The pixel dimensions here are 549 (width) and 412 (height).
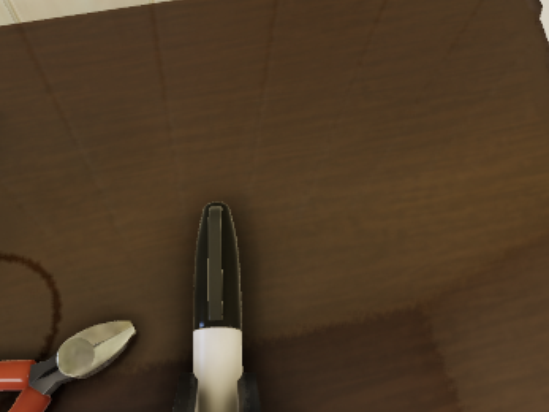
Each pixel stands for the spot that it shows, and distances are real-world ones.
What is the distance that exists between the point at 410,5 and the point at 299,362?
0.209 metres

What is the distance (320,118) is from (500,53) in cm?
11.0

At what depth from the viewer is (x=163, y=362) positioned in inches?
6.84

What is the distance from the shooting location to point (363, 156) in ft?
0.744

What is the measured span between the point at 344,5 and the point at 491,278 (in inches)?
6.56

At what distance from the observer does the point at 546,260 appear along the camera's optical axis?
0.213 m

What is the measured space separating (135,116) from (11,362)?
12.4 cm

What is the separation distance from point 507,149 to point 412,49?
0.237 feet

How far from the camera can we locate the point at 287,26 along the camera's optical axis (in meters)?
0.259

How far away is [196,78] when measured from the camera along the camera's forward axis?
23.7 centimetres

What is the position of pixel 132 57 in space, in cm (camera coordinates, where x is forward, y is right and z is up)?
(23.8, -7.7, 7.8)

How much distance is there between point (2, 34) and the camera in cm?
23.6

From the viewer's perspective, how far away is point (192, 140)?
220mm

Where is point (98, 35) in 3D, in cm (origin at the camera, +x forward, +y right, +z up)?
(24.2, -9.6, 9.2)

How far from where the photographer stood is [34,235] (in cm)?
18.9

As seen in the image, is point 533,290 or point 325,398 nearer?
point 325,398

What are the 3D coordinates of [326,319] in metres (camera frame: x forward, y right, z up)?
(0.189, 0.020, -0.047)

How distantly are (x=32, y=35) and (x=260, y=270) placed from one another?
17.8 cm

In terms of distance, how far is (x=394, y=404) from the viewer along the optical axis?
0.585 feet
